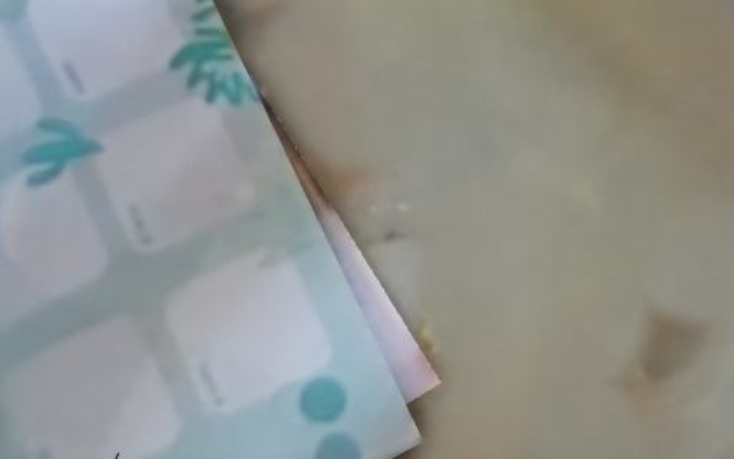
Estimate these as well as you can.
(1) Measure the straight-line distance from the point at (293,289) to the point at (99,12). [inches] Roughly is fine.
Solution: Approx. 6 in.
(2) At what distance from the camera does the point at (92,227) appear? [inches] Roughly is fine.
Solution: Approx. 12 in.
(3) Estimate how far from the lens the point at (99,12) is. [inches] Roughly is fine.
Solution: Approx. 13 in.
(4) Checking: how far is the point at (293,289) from my camera right now? [inches] Roughly is fine.
Solution: Approx. 12 in.
(5) What is the depth value of the point at (171,213)? [inches] Roughly is fine.
Solution: Approx. 12 in.
(6) What is the true 3D distance from the point at (92,227) to the point at (382,291)? [inches] Roughly is fine.
Solution: Approx. 5 in.
(7) Please estimate how far the point at (171,213) lies from the point at (288,200). [inches] Roughly is fine.
Solution: Approx. 2 in.
(8) The point at (311,274) is how far from the camera? [inches] Roughly is fine.
Solution: Approx. 12 in.
